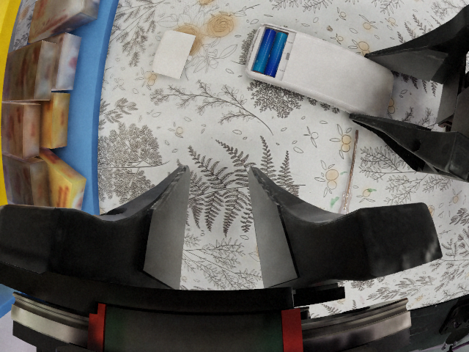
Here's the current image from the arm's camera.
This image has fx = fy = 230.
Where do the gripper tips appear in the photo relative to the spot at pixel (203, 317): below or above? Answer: Above.
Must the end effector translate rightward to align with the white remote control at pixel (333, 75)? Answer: Yes.
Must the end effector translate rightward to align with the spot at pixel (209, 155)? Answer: No.
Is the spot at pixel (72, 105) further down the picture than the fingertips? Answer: No.
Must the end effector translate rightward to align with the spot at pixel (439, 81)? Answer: Yes.
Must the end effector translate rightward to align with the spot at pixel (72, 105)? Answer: No.
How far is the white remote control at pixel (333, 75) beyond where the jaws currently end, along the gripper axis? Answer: 7.8 centimeters.
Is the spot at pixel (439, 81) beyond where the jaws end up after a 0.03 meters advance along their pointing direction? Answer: Yes.
